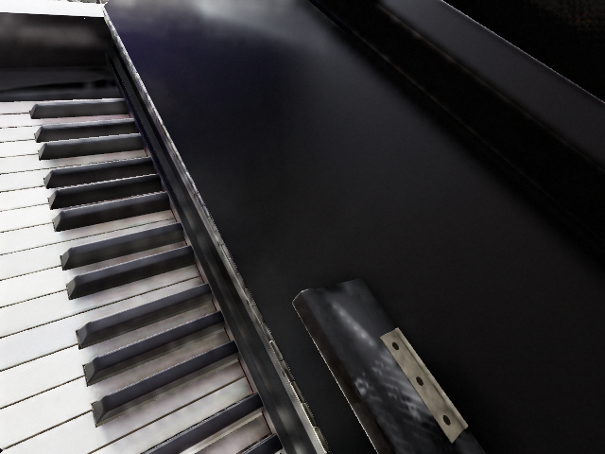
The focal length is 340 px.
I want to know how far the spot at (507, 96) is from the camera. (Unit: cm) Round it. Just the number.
14

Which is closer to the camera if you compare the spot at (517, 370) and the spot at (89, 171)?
spot at (517, 370)

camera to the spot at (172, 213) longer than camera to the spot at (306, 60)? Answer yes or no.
Yes

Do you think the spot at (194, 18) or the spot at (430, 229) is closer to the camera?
spot at (430, 229)

